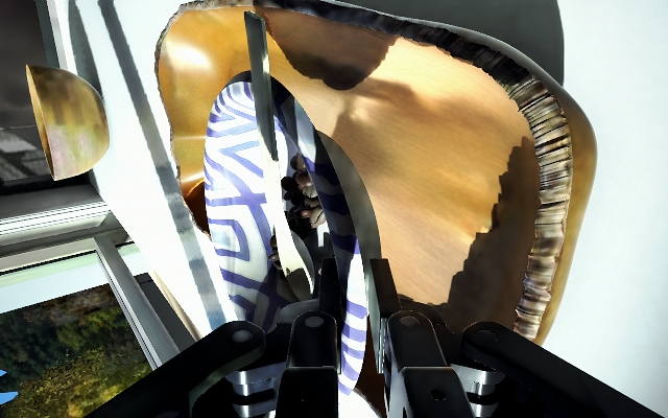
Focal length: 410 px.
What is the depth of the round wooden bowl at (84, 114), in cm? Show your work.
Real span ≈ 26.4 cm
Edges: (58, 68), (84, 172)
Span in pixels = √((84 - 58)² + (172 - 68)²) = 107 px
Distance from the camera = focal length · real span / span in pixels = 410 · 26.4 / 107 = 101.2 cm
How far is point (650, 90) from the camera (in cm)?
17.5
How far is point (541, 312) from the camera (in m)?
0.179
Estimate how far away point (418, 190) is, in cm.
26.8
